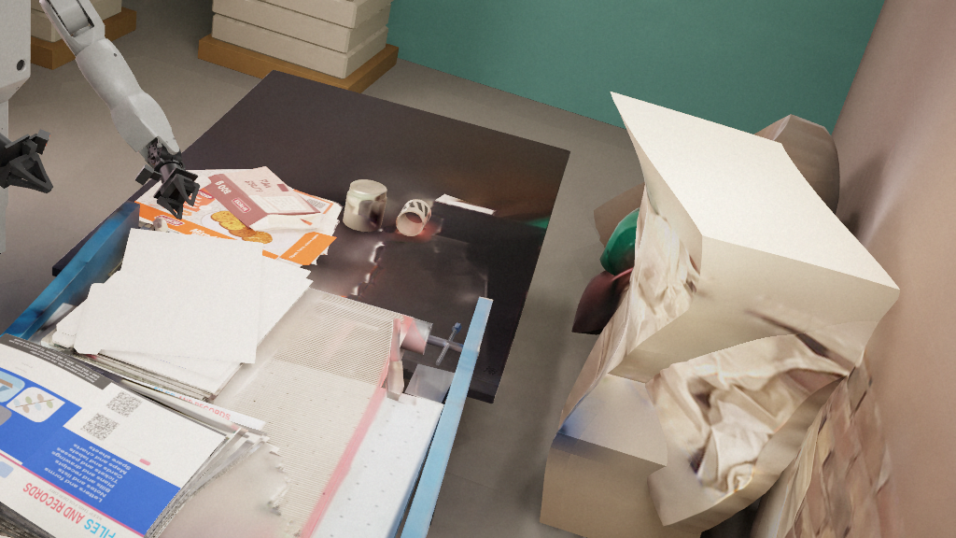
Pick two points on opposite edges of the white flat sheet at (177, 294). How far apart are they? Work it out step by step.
Real size ≈ 36.5 cm
Edges: (89, 289), (259, 300)
Size in the image = √((259 - 89)² + (300 - 289)²) = 170 px
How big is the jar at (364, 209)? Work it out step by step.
Real size ≈ 15.7 cm
Edges: (361, 231), (369, 180)
Size in the image = √((369 - 361)² + (231 - 180)²) = 52 px
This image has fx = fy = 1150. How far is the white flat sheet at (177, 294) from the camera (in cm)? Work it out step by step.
Depth = focal length · real size / size in the image = 1150 · 36.5 / 170 = 246.9 cm
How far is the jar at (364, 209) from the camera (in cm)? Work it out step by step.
Depth = focal length · real size / size in the image = 1150 · 15.7 / 52 = 347.2 cm
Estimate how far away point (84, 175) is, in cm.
450.2
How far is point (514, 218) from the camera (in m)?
3.686
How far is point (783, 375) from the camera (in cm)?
272.9
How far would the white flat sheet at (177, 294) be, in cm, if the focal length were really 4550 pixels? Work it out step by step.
Depth = focal length · real size / size in the image = 4550 · 36.5 / 170 = 976.9 cm
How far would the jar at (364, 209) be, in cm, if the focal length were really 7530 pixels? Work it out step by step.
Depth = focal length · real size / size in the image = 7530 · 15.7 / 52 = 2273.5 cm
